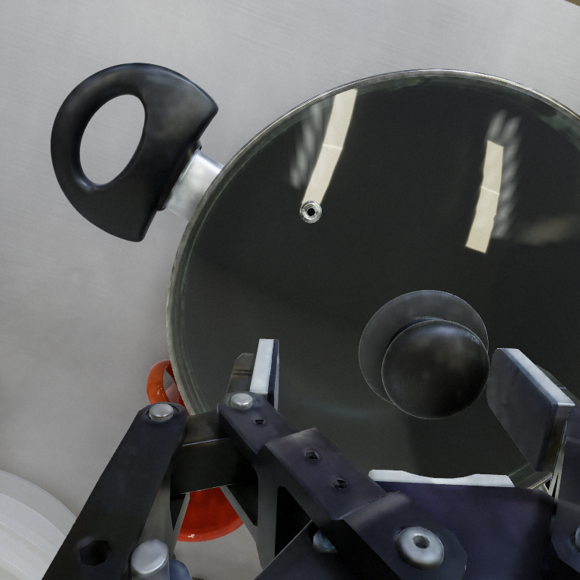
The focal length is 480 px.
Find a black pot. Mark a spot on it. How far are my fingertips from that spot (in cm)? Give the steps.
Where the fingertips would meet: at (378, 357), depth ~ 17.1 cm
Black pot: at (122, 214), depth ~ 22.4 cm
Ahead = object depth - fingertip depth = 22.4 - 17.1 = 5.3 cm
Right of the fingertips ~ -11.1 cm
Down from the fingertips ~ -6.0 cm
Total distance = sqrt(ahead**2 + right**2 + down**2) = sqrt(5.3**2 + (-11.1)**2 + (-6.0)**2) = 13.7 cm
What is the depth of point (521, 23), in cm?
29.6
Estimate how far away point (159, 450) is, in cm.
9.8
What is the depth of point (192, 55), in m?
0.299
